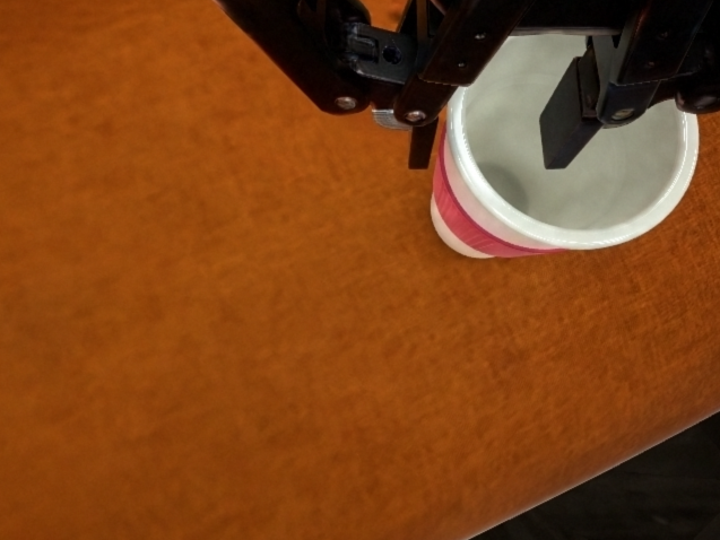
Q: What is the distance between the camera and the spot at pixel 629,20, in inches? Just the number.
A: 3.0
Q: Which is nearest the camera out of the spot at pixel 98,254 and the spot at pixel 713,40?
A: spot at pixel 713,40
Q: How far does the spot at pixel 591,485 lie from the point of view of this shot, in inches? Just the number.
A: 30.3
